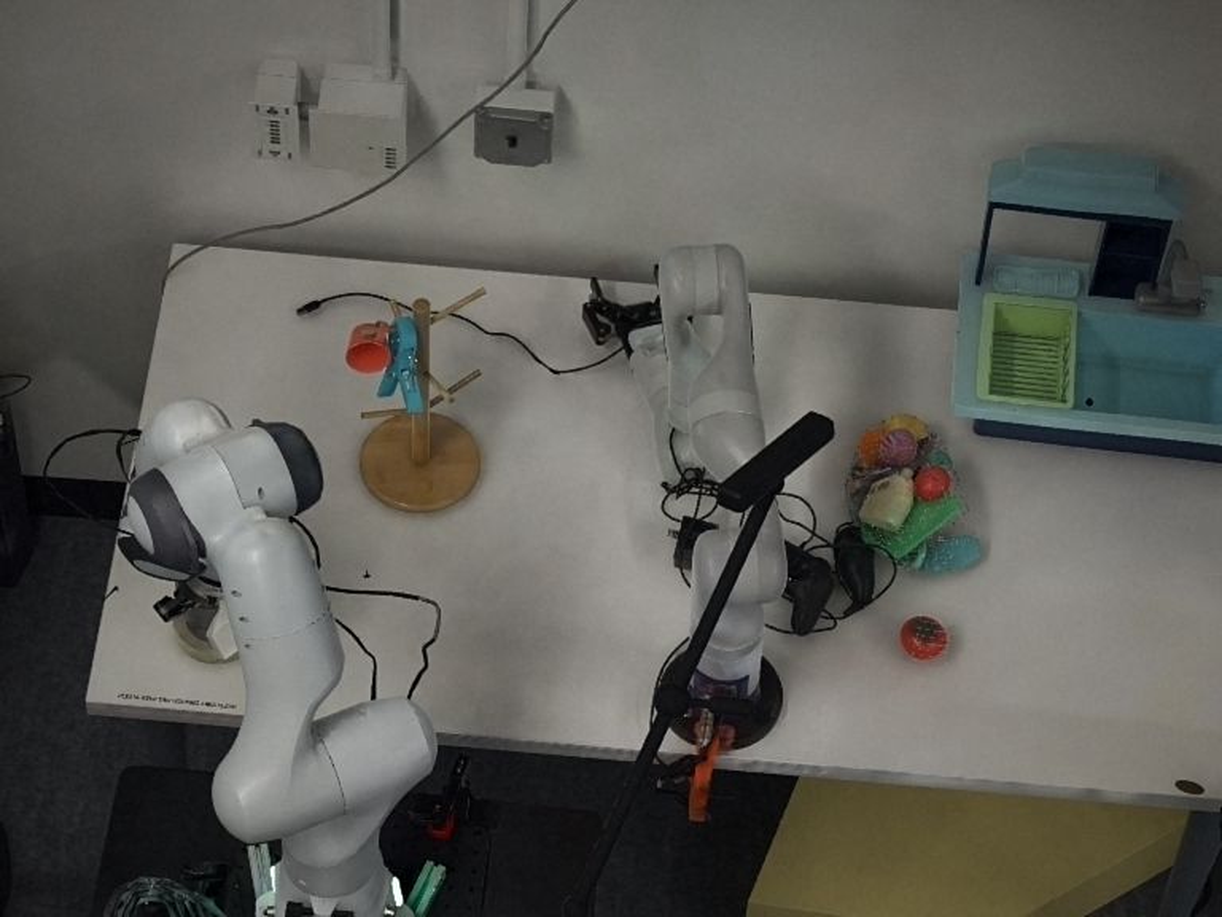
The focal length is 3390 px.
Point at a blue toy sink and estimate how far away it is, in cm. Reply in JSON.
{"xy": [1138, 344], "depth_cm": 468.4}
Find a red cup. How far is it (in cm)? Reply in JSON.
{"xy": [366, 347], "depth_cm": 434.4}
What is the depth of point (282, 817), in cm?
368.4
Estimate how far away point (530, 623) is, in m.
4.43
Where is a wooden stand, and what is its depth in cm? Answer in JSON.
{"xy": [446, 462], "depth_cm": 455.4}
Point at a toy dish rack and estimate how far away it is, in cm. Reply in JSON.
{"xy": [998, 317], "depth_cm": 466.1}
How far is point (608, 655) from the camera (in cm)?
440.5
